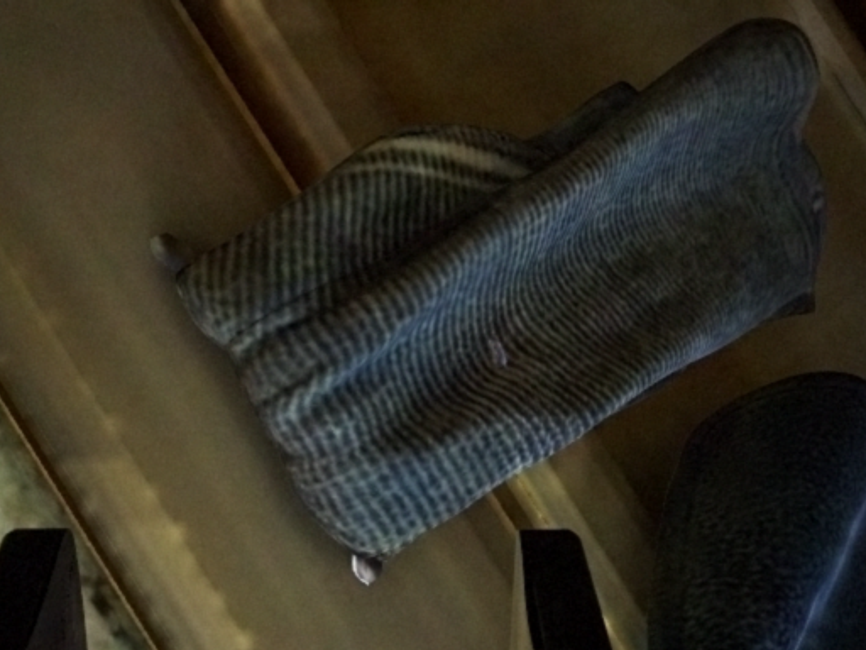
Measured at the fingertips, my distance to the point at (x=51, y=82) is 12.0 in.
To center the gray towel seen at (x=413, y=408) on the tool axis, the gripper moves 0.9 in right and 3.4 in down.
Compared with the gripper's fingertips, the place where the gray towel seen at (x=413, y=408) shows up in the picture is higher.
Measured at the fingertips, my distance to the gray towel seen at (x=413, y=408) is 10.1 in.
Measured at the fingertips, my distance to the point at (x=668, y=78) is 16.2 in.
